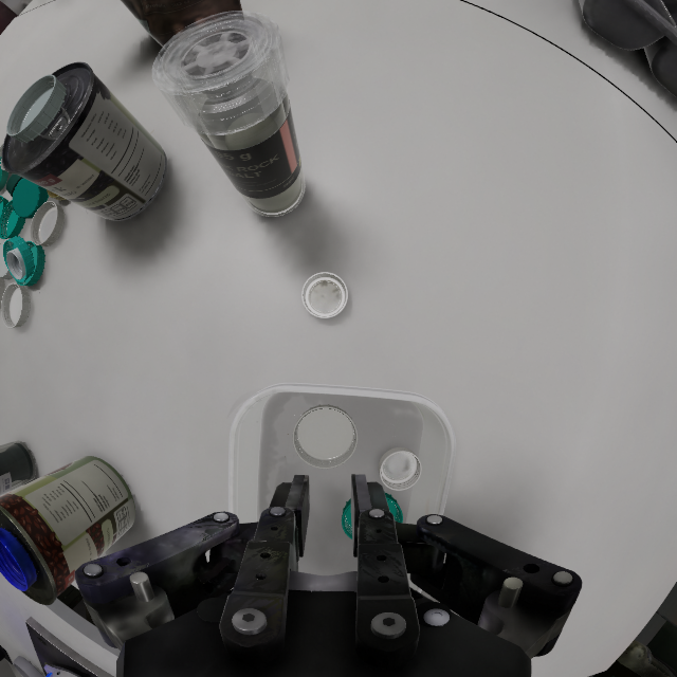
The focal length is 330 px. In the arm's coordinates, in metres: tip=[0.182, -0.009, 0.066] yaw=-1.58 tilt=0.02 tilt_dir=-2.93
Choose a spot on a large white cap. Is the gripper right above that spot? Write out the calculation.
Large white cap: pixel (328, 423)
Spot straight below the gripper: (332, 450)
Error right in the picture ~ -0.002 m
Error up in the picture ~ 0.018 m
Picture right, in the arm's axes = (cos(yaw), sin(yaw)) = (cos(-1.58), sin(-1.58)) = (-0.009, -1.000)
Picture up, in the arm's axes = (-sin(yaw), cos(yaw)) = (1.000, -0.009)
Move = error right * picture right + error up * picture up = -0.002 * (-0.009, -1.000) + 0.018 * (1.000, -0.009) = (0.018, 0.002) m
New position = tip + move = (0.182, -0.009) + (0.018, 0.002) = (0.200, -0.007) m
Length of the move = sqrt(0.018**2 + 0.002**2) = 0.018 m
Lined up (within 0.02 m)? 0.018 < 0.02, so yes
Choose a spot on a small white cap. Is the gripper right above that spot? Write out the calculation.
Small white cap: pixel (399, 469)
Spot straight below the gripper: (332, 450)
Error right in the picture ~ 0.044 m
Error up in the picture ~ -0.015 m
Picture right, in the arm's axes = (cos(yaw), sin(yaw)) = (cos(-1.58), sin(-1.58)) = (-0.009, -1.000)
Picture up, in the arm's axes = (-sin(yaw), cos(yaw)) = (1.000, -0.009)
Move = error right * picture right + error up * picture up = 0.044 * (-0.009, -1.000) + (-0.015) * (1.000, -0.009) = (-0.015, -0.044) m
New position = tip + move = (0.182, -0.009) + (-0.015, -0.044) = (0.167, -0.053) m
Length of the move = sqrt((-0.015)**2 + (-0.044)**2) = 0.046 m
Lined up (within 0.02 m)? 0.046 >= 0.02, so no
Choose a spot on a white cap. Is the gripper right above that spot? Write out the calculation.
White cap: pixel (46, 214)
Spot straight below the gripper: (332, 450)
Error right in the picture ~ -0.263 m
Error up in the picture ~ 0.187 m
Picture right, in the arm's axes = (cos(yaw), sin(yaw)) = (cos(-1.58), sin(-1.58)) = (-0.009, -1.000)
Picture up, in the arm's axes = (-sin(yaw), cos(yaw)) = (1.000, -0.009)
Move = error right * picture right + error up * picture up = -0.263 * (-0.009, -1.000) + 0.187 * (1.000, -0.009) = (0.189, 0.261) m
New position = tip + move = (0.182, -0.009) + (0.189, 0.261) = (0.371, 0.252) m
Length of the move = sqrt(0.189**2 + 0.261**2) = 0.322 m
Lined up (within 0.02 m)? 0.322 >= 0.02, so no
